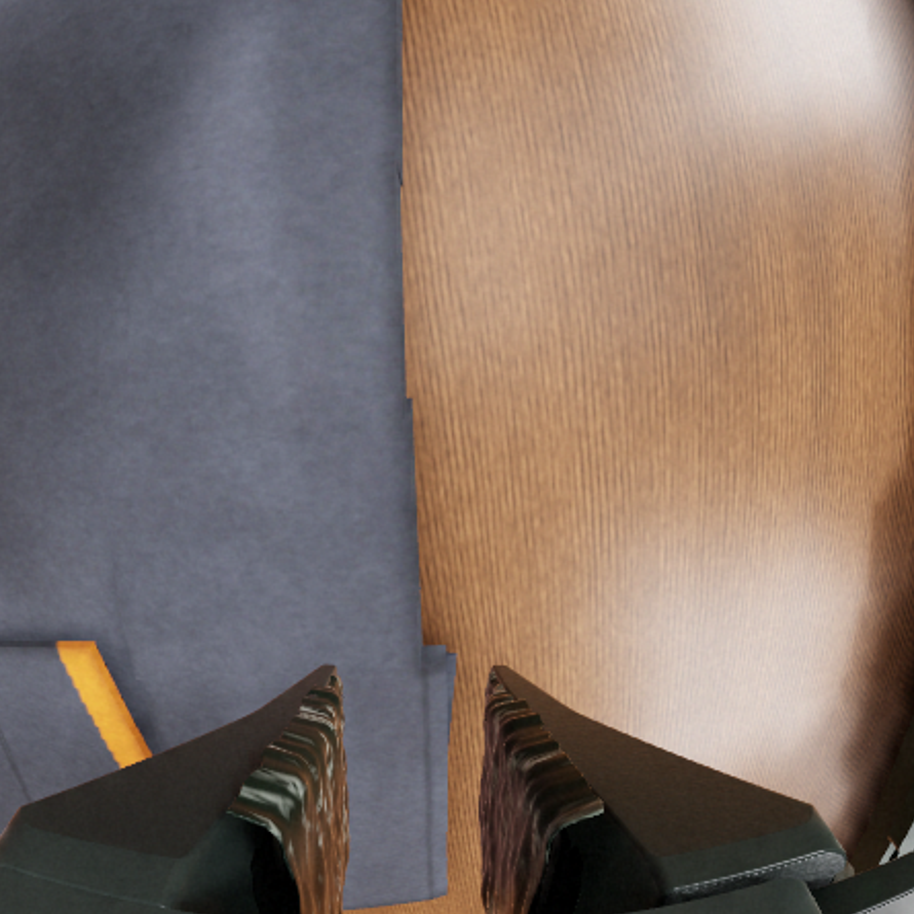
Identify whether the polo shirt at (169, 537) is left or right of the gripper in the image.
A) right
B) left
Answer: B
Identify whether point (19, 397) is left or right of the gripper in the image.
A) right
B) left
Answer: B
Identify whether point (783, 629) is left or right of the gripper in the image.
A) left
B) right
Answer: B
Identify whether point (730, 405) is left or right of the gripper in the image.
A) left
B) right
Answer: B
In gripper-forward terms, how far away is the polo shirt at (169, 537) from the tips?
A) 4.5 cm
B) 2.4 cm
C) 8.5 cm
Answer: A
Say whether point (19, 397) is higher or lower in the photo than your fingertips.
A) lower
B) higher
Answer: B
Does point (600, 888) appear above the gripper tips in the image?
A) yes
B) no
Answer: B
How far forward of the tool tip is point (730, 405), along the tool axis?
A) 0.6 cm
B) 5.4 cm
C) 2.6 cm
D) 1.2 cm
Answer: B
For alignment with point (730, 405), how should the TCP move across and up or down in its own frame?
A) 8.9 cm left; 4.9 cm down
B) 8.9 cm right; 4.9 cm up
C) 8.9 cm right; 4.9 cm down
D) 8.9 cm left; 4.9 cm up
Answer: B
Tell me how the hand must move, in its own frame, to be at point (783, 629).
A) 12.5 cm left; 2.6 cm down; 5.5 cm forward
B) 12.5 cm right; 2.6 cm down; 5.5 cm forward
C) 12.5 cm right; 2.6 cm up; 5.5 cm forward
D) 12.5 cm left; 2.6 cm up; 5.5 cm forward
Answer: B
